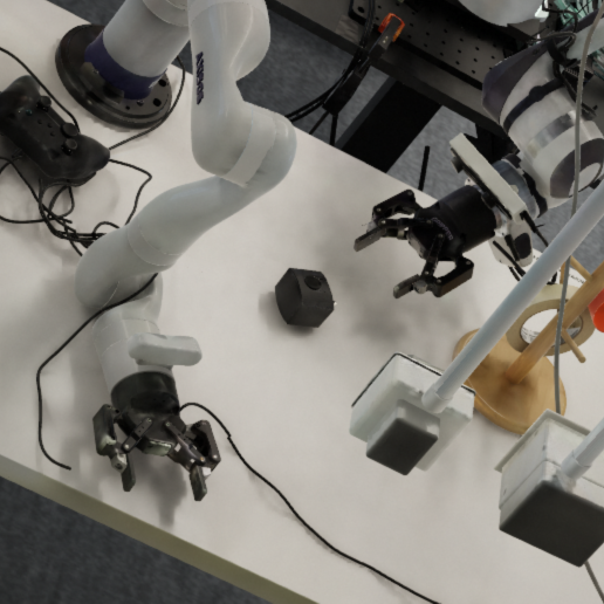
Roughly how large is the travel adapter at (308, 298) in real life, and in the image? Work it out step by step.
Physical size ~ 7.6 cm
Edge pixels: (275, 294), (334, 301)
Size in pixels = sqrt((334 - 275)**2 + (301 - 294)**2) = 59 px
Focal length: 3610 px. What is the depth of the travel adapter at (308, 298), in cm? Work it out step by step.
Distance from the camera = focal length * physical size / size in pixels = 3610 * 7.6 / 59 = 465.0 cm
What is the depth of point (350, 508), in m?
4.30
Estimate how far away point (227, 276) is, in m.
4.45
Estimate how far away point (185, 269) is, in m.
4.42
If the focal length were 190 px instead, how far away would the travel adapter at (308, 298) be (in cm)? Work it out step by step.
Distance from the camera = focal length * physical size / size in pixels = 190 * 7.6 / 59 = 24.5 cm
